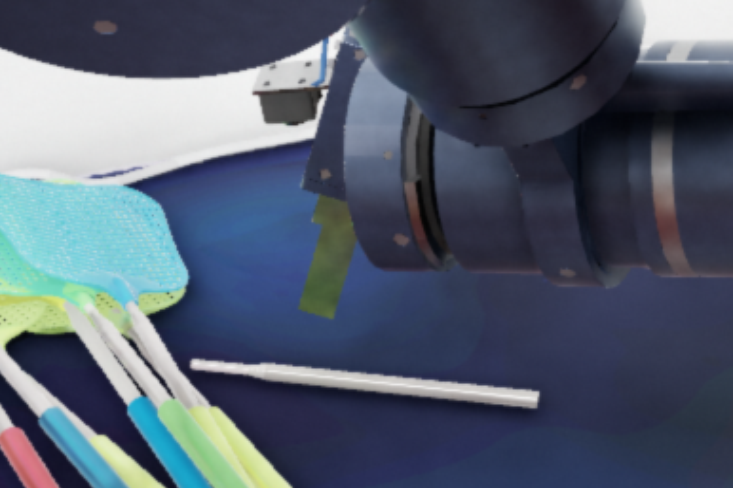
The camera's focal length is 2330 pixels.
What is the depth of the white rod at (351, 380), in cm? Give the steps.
Physical size ≈ 16.6 cm
Endpoints: (191, 364), (537, 399)
Size in pixels = sqrt((537 - 191)^2 + (399 - 364)^2) = 348 px
Depth = focal length * physical size / size in pixels = 2330 * 16.6 / 348 = 111.1 cm
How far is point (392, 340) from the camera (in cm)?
115.6
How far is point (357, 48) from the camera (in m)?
0.938
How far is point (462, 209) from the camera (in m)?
0.715
